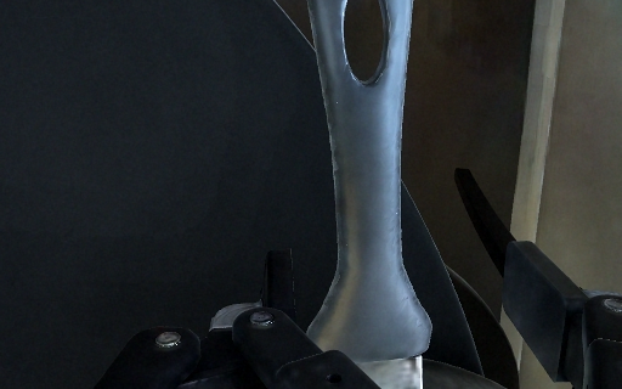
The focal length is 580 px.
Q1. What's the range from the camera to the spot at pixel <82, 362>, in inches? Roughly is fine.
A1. 12 inches

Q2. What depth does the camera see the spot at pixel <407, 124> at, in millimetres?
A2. 1045 millimetres

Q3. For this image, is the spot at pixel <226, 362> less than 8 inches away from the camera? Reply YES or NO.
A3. YES

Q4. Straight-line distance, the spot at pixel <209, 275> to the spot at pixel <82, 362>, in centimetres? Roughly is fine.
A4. 8 centimetres

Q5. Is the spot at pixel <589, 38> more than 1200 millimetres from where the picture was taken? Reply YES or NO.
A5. NO

